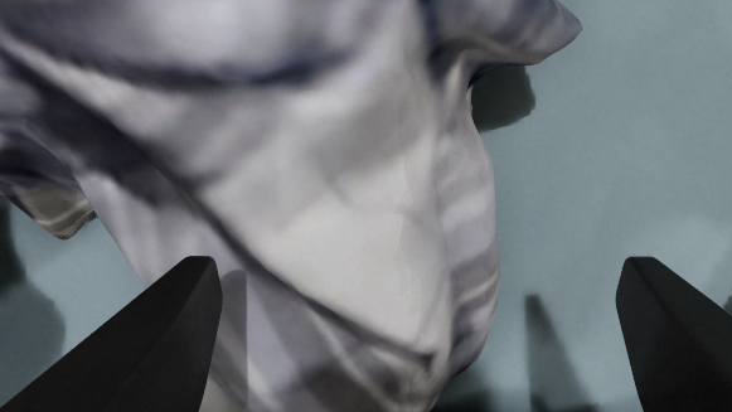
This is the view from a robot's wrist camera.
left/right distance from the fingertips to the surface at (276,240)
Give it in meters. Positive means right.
-0.025
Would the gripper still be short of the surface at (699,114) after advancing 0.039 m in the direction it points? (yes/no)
Yes
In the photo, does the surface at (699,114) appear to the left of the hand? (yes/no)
No
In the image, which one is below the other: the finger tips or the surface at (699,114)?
The finger tips
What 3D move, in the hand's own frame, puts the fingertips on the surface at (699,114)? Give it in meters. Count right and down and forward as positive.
(0.086, 0.013, 0.084)
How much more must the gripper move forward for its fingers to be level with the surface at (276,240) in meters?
0.011
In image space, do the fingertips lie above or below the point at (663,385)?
Above
